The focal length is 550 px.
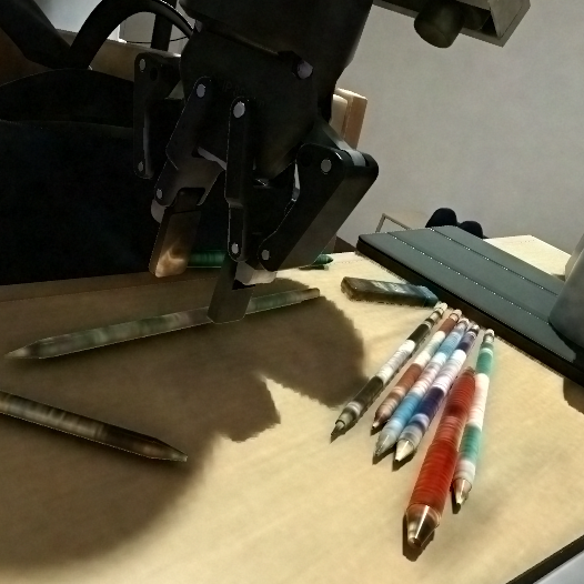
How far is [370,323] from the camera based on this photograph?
1.194 ft

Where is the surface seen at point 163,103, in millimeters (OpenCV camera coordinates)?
(-68, -98, 297)

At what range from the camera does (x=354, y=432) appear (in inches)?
10.01

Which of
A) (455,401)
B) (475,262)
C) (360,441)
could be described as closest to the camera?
(360,441)

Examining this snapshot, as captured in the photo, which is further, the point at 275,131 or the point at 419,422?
the point at 419,422

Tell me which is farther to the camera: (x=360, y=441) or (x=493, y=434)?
(x=493, y=434)

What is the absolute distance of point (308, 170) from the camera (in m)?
0.22

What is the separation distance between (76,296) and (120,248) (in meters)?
0.09

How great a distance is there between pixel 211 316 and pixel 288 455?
0.270 feet

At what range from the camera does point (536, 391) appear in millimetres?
353

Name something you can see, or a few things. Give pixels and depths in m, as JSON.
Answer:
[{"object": "blue pencil", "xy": [435, 368], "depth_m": 0.319}, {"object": "multicoloured pencil", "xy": [28, 351], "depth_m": 0.222}, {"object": "red pen", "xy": [451, 426], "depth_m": 0.261}, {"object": "dark rectangular slab", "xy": [530, 294], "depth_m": 0.487}]

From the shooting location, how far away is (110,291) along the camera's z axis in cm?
29.7

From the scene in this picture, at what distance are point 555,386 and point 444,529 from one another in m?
0.19

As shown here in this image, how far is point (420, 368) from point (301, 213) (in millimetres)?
135

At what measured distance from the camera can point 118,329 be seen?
0.25 meters

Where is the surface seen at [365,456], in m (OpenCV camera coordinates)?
(0.033, 0.073, 0.241)

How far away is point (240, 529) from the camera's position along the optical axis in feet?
0.60

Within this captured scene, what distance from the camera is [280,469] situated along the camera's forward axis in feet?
0.71
